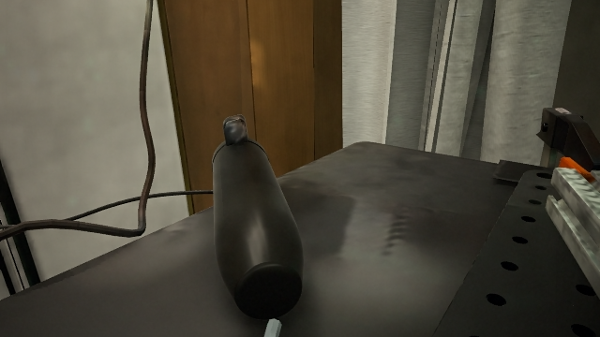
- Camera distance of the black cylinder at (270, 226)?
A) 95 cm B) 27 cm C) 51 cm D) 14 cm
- D
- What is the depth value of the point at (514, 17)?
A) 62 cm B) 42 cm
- A
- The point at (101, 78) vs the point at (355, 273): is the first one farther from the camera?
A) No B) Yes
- B
